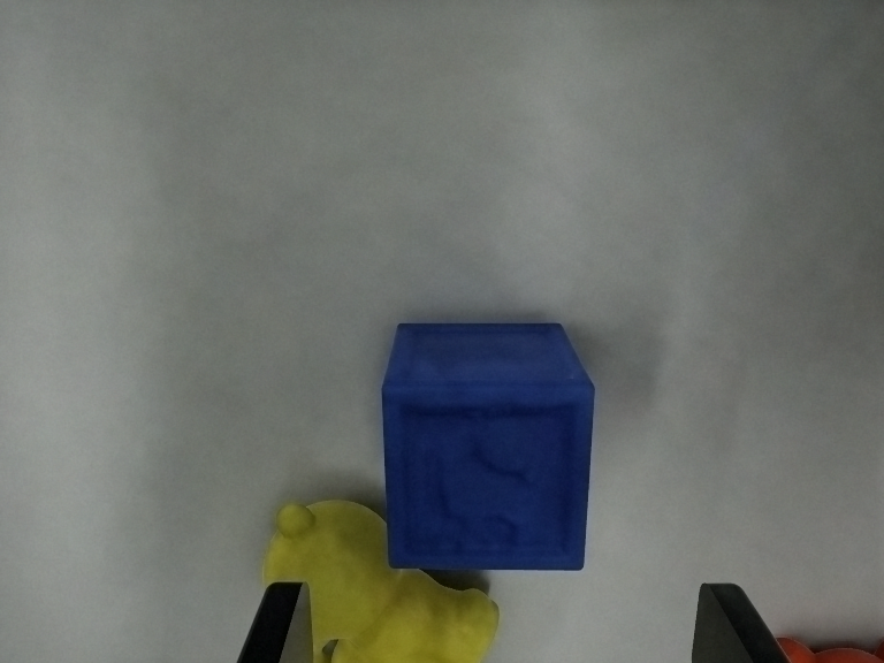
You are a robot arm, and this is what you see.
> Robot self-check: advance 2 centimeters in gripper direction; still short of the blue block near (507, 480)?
yes
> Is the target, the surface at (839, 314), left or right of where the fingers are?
For the surface at (839, 314), it's right.
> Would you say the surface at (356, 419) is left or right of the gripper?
Left for the surface at (356, 419).
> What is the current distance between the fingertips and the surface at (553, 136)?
It's 12.9 centimeters.
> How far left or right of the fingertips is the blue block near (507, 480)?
0.5 centimeters to the right or so.
